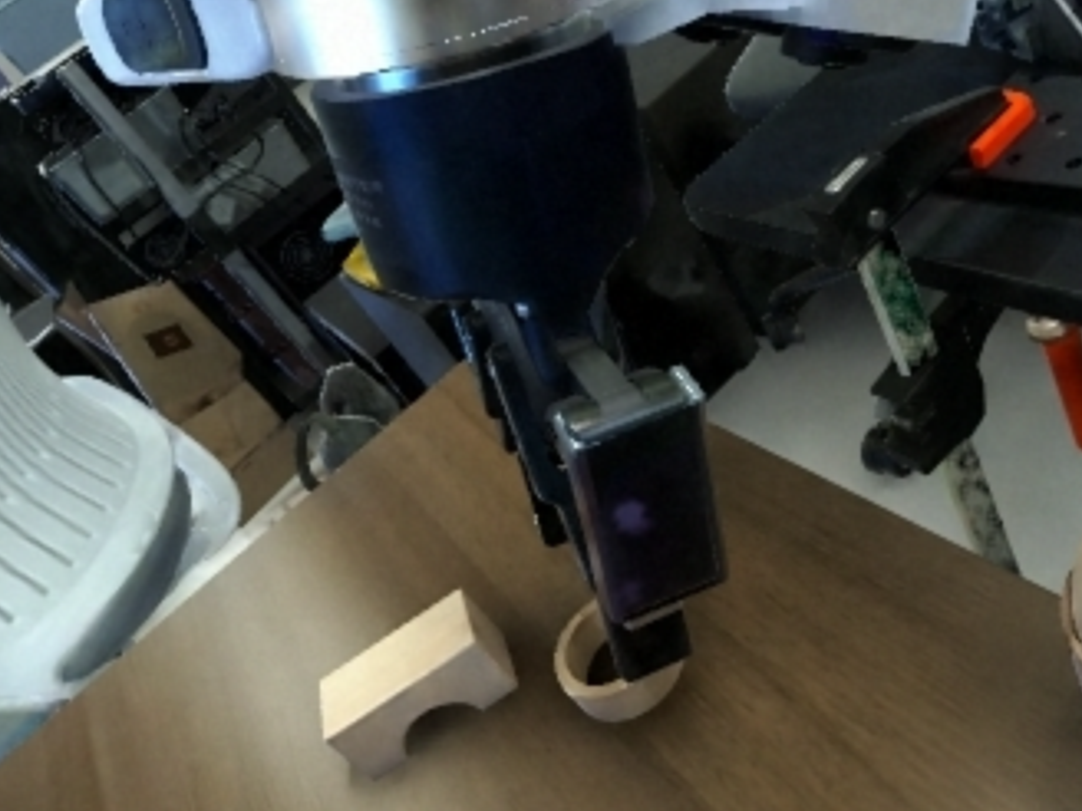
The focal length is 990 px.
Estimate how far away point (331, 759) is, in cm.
36.6
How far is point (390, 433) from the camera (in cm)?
52.7
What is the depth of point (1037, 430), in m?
1.231
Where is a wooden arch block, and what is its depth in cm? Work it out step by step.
Position in the image: (470, 651)
Edge pixels: (327, 744), (500, 629)
Size in the image = √((500 - 327)² + (744 - 629)²) = 208 px
Physical size ≈ 6.8 cm
Distance from the camera = focal length × physical size / size in the image = 990 × 6.8 / 208 = 32.4 cm
